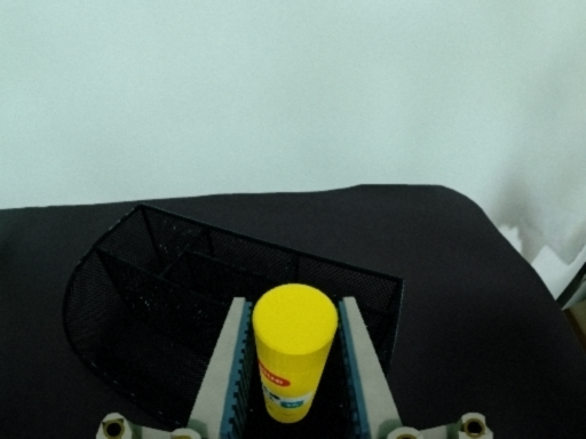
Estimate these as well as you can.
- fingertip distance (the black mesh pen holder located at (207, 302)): 0.073 metres
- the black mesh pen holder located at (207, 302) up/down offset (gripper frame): down 0.029 metres
